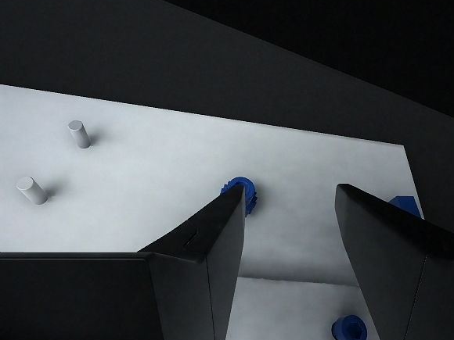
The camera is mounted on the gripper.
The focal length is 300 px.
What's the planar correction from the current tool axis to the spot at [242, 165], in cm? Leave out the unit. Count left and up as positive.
[2.3, -2.4]
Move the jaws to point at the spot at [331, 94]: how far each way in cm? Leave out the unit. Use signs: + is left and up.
[-5.2, 0.9]
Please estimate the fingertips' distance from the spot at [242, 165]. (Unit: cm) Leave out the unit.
9.3
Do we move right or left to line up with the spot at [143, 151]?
left
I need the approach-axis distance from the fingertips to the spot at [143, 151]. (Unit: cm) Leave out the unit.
8.0
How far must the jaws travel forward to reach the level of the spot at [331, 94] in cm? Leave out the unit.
17.2
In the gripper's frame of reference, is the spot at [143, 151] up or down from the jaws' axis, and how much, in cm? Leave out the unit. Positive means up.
-1.2
